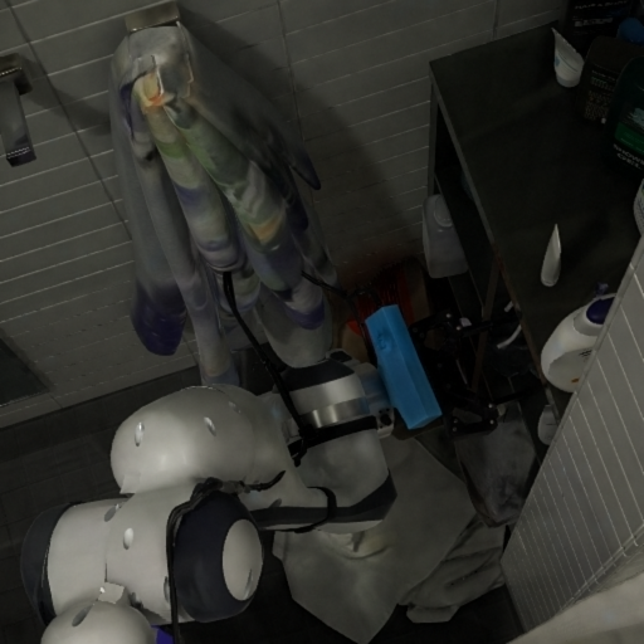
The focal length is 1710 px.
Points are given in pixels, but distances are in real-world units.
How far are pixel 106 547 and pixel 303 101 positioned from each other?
0.624 m

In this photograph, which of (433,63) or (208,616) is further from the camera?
(433,63)

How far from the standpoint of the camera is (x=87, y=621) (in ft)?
4.520

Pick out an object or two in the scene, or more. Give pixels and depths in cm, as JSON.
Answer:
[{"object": "colourful patterned towel", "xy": [210, 140], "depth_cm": 157.8}, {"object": "small white tube", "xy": [571, 69], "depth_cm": 179.7}]

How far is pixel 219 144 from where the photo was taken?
5.229 feet

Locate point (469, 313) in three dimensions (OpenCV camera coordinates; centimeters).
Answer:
(20.1, -1.1, 232.5)

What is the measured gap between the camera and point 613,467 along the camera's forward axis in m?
1.366

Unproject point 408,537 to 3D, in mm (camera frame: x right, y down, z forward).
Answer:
(131, 327, 2587)

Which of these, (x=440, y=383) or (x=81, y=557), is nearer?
(x=81, y=557)

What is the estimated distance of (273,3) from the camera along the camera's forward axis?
1611 millimetres

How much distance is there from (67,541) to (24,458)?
4.279ft

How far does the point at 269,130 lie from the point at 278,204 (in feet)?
0.261

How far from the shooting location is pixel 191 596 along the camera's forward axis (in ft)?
4.606

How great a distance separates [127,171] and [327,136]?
311 mm

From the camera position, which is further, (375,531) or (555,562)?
(375,531)

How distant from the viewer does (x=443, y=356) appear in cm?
195.8

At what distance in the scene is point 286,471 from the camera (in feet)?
5.326

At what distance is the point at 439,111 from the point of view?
193.4 centimetres
